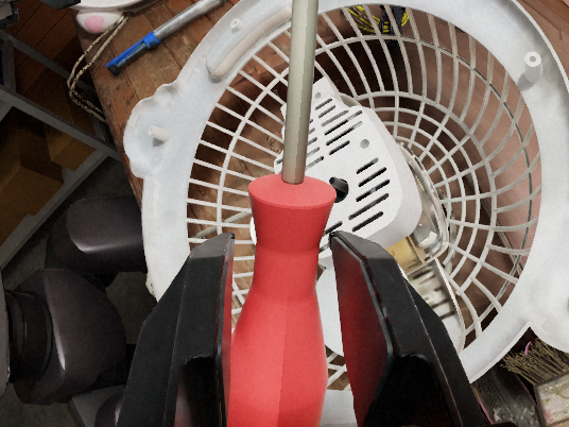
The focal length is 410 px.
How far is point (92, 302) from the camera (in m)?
0.40
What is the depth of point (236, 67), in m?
0.26
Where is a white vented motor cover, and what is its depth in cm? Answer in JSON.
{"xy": [399, 204], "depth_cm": 19.2}
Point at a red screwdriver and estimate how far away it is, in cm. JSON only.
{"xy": [285, 244], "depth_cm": 8.7}
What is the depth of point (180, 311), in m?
0.07
